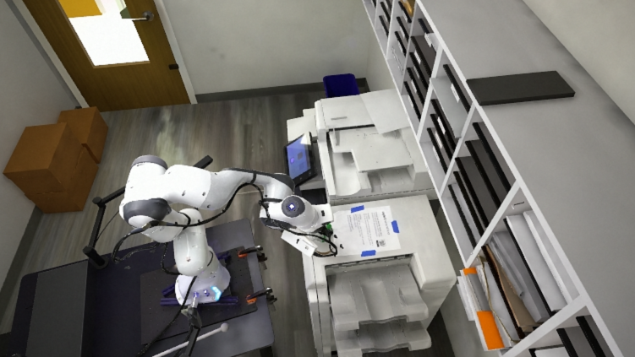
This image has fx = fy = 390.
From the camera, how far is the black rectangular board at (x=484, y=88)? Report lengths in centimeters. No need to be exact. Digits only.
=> 95
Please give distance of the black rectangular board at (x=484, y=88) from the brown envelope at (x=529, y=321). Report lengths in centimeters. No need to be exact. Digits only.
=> 54
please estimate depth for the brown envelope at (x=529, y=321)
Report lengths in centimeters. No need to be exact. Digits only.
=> 81
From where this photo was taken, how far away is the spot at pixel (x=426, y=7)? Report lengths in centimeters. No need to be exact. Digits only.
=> 121
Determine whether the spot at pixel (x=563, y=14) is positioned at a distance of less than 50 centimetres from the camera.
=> no
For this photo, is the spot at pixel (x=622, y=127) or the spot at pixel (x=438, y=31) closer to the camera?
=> spot at pixel (x=622, y=127)
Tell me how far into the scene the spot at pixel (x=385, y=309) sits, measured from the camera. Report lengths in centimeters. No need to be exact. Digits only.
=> 146
